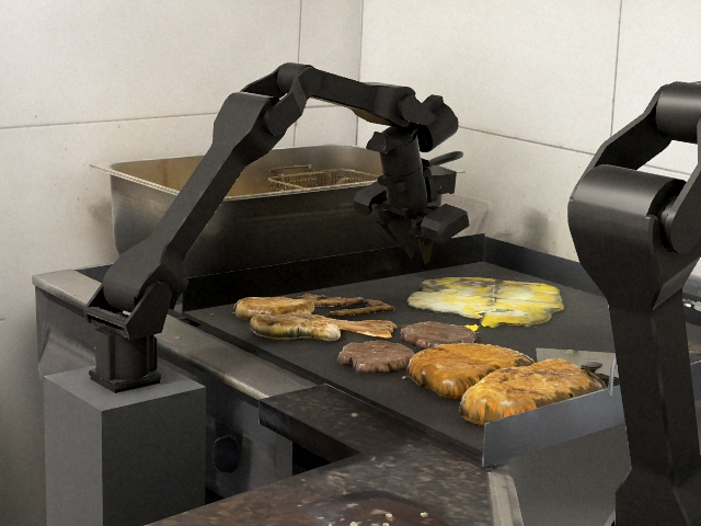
Prompt: Range to the fried egg at <456, 283>?
(a) 3.5m
(b) 2.0m
Response: (b)

Prompt: Which is nearest the camera out of pixel <583, 476> and pixel <602, 282>?
(a) pixel <602, 282>
(b) pixel <583, 476>
Response: (a)

Prompt: Are the camera and pixel <623, 282> separated by more than 1m?
(a) No
(b) Yes
Response: (a)

Prompt: Camera-to-pixel <482, 301> range?
(a) 1.0m
(b) 1.9m
Response: (b)

Prompt: Please estimate how far the pink brown bacon strip at <380, 331> lies from pixel <157, 512>.
(a) 0.3m
(b) 0.4m
Response: (b)

